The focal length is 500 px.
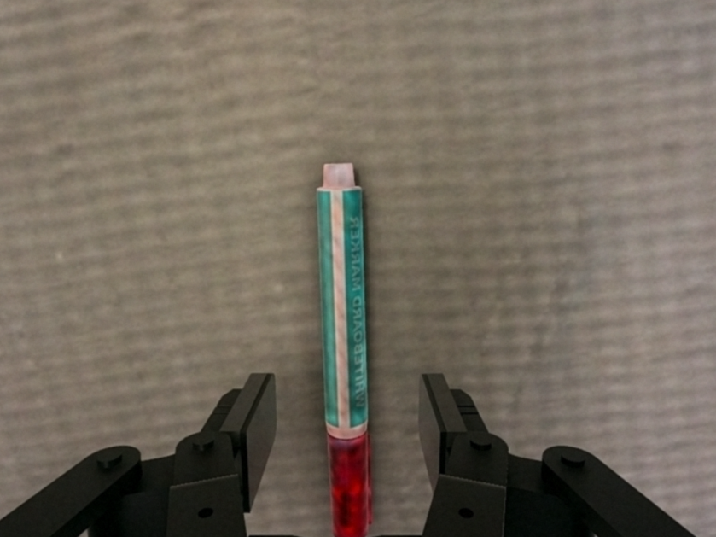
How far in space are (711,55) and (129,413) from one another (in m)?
0.258

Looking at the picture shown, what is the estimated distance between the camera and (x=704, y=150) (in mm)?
181

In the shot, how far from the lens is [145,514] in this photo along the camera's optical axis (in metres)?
0.106

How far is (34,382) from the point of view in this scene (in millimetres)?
202

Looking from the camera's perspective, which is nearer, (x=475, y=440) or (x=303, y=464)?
(x=475, y=440)

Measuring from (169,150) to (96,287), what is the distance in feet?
0.199

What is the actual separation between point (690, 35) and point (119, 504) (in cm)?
22.2

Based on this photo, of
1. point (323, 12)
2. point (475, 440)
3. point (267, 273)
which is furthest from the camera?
point (267, 273)

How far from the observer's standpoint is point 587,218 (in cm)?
18.7

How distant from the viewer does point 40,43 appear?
17.4 centimetres

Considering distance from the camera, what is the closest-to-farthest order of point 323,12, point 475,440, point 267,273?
1. point 475,440
2. point 323,12
3. point 267,273

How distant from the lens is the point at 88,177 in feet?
0.603

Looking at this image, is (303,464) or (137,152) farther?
(303,464)

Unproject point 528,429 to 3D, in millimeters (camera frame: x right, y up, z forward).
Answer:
(70, -65, 205)

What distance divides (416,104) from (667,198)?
0.329 ft

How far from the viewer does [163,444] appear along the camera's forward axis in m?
0.207

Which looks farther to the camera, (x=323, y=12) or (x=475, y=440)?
(x=323, y=12)

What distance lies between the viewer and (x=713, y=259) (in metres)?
0.190

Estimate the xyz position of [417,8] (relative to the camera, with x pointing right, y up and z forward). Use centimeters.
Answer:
(2.1, 9.1, 17.1)

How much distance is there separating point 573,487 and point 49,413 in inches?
7.82

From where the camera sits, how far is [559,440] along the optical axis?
0.207 meters

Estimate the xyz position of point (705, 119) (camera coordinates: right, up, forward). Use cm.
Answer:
(12.6, 5.4, 17.9)

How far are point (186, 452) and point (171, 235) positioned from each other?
10.0 cm
